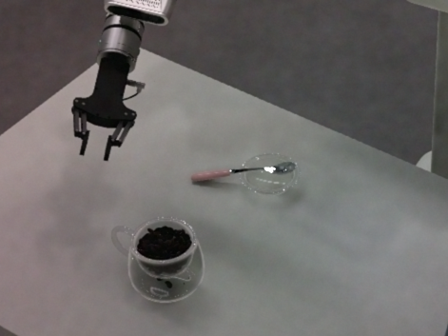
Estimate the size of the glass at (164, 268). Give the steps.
True size: about 12.0 cm
Edge pixels: (148, 220), (175, 301)
Size in pixels = sqrt((175 - 148)^2 + (301 - 220)^2) = 85 px
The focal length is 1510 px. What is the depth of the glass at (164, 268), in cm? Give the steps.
Depth = focal length * true size / size in pixels = 1510 * 12.0 / 85 = 213.2 cm
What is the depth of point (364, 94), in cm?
361.8
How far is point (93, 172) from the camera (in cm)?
229.7
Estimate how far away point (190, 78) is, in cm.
246.6
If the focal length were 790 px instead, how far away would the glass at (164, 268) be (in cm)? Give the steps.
Depth = focal length * true size / size in pixels = 790 * 12.0 / 85 = 111.5 cm
